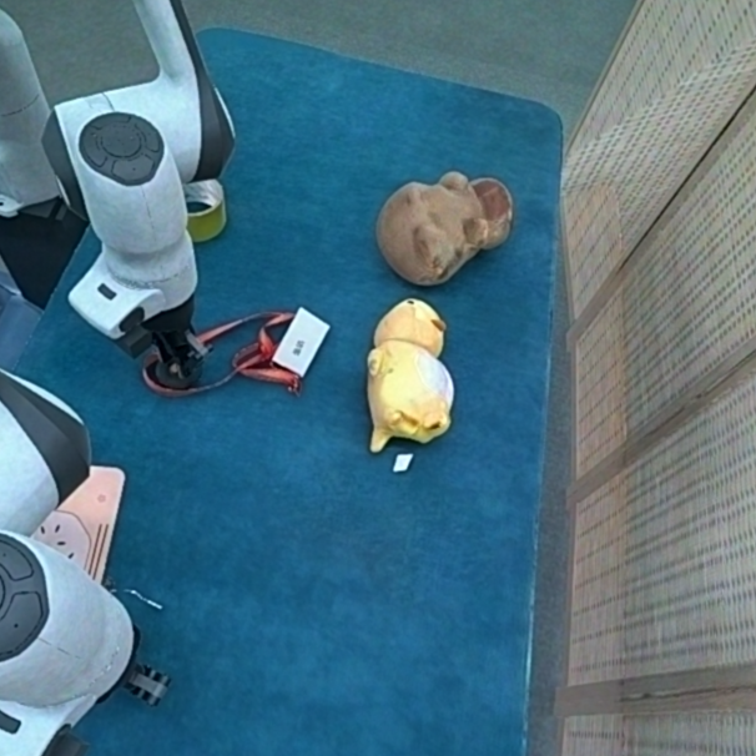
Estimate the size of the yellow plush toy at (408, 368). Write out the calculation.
True size ≈ 18.8 cm
Edges: (405, 300), (412, 439)
Size in the image = √((412 - 405)² + (439 - 300)²) = 139 px
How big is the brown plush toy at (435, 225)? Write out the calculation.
True size ≈ 20.6 cm
Edges: (386, 259), (500, 182)
Size in the image = √((500 - 386)² + (259 - 182)²) = 138 px
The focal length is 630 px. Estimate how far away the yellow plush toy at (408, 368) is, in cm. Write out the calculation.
Depth = focal length × true size / size in the image = 630 × 18.8 / 139 = 85.2 cm
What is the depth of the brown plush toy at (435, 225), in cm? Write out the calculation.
Depth = focal length × true size / size in the image = 630 × 20.6 / 138 = 94.0 cm
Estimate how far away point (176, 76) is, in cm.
59.4
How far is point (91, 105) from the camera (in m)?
0.580
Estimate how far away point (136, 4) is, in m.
0.565
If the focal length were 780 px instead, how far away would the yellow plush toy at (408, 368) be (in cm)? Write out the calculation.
Depth = focal length × true size / size in the image = 780 × 18.8 / 139 = 105.5 cm
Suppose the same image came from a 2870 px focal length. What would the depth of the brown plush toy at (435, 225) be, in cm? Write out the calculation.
Depth = focal length × true size / size in the image = 2870 × 20.6 / 138 = 428.4 cm
